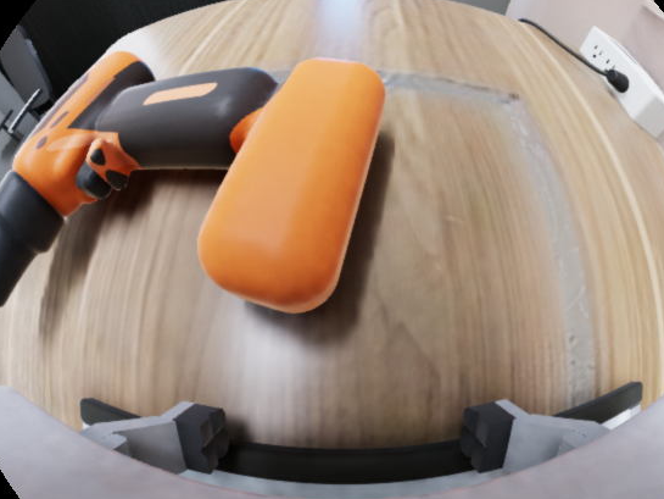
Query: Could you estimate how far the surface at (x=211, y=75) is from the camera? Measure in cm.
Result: 9.4 cm
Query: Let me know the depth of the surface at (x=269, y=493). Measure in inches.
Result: 2.7 in
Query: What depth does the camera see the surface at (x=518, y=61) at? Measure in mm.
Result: 165 mm
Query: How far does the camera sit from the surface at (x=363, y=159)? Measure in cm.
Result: 8.5 cm
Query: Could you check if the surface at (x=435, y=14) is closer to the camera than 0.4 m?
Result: yes
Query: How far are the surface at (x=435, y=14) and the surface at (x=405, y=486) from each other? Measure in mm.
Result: 351 mm
